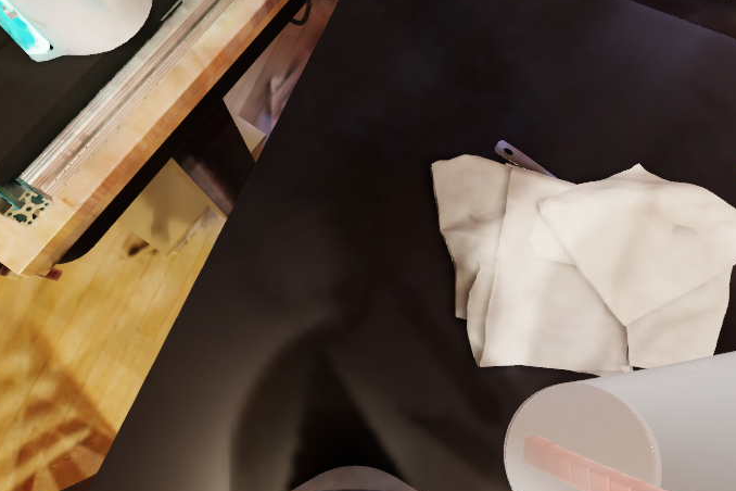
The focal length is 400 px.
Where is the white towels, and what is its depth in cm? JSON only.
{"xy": [558, 301], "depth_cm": 45.2}
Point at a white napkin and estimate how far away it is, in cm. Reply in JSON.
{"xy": [611, 243], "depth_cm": 44.1}
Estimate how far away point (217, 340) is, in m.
0.445
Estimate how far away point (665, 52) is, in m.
0.532
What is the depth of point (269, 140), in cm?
49.4
